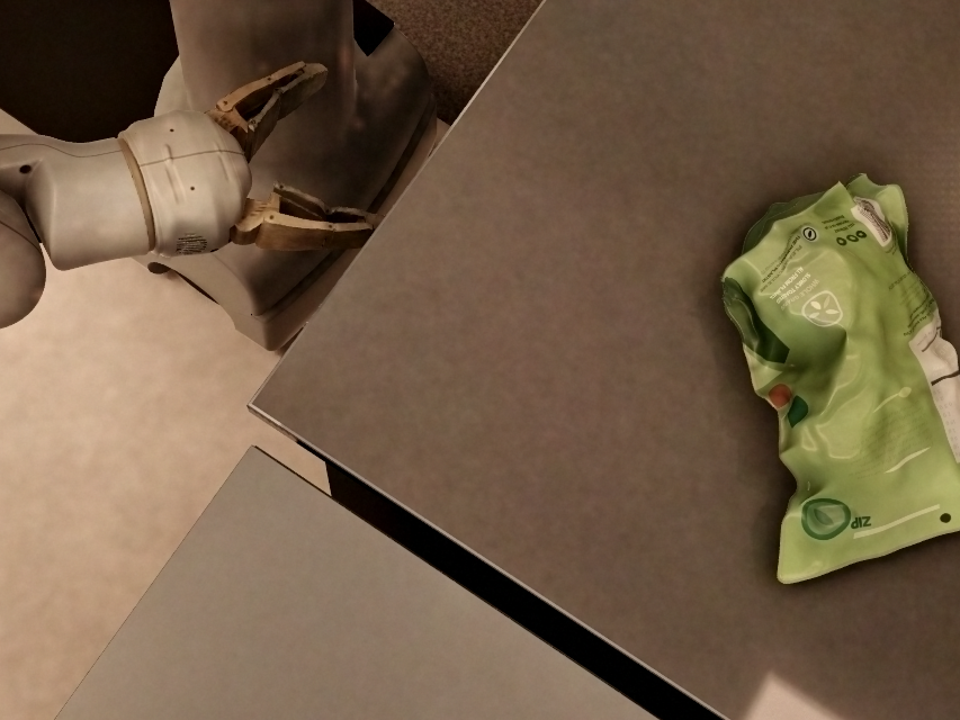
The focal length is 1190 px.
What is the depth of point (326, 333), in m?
0.649
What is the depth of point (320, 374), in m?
0.643
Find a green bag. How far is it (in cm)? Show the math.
Pixel: (885, 449)
Edges: (802, 197), (923, 540)
Span in the image = √((923 − 802)² + (540 − 197)²) = 364 px
Real span ≈ 19.5 cm
Distance = focal length × real span / span in the image = 1190 × 19.5 / 364 = 63.8 cm
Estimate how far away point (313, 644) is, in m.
0.614
